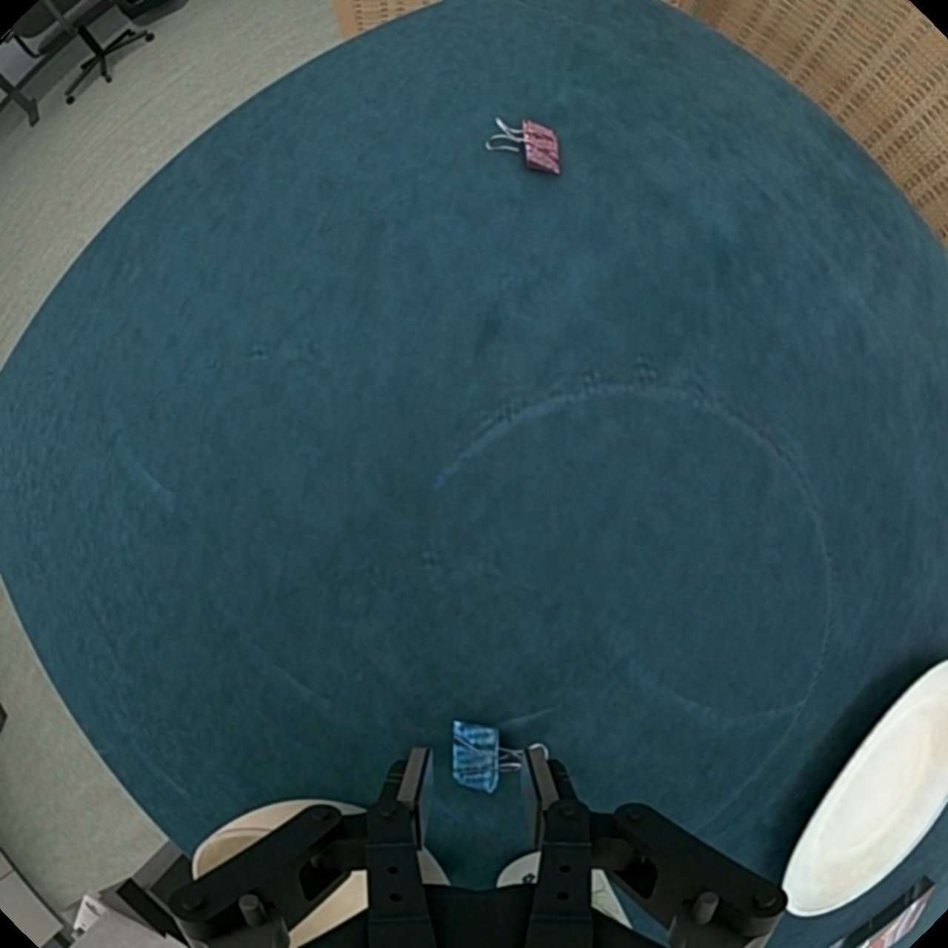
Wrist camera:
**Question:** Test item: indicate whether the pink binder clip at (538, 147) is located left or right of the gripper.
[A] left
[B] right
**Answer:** [B] right

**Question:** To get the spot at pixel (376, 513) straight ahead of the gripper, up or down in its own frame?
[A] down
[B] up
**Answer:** [B] up

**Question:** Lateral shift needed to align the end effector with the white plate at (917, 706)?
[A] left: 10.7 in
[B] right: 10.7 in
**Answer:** [B] right: 10.7 in

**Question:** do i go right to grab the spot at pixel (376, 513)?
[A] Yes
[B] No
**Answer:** [B] No

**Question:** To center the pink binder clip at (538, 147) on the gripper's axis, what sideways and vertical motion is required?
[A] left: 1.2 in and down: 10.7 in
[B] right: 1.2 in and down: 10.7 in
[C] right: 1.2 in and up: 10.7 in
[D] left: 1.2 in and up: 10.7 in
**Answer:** [C] right: 1.2 in and up: 10.7 in

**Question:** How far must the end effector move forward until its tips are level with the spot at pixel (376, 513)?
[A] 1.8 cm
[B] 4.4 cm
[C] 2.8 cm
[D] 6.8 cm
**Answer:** [C] 2.8 cm

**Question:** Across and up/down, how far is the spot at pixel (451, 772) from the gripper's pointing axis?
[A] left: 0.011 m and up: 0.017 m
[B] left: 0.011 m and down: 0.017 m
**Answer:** [B] left: 0.011 m and down: 0.017 m

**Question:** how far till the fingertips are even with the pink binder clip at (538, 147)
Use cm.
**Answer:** 1.6 cm.

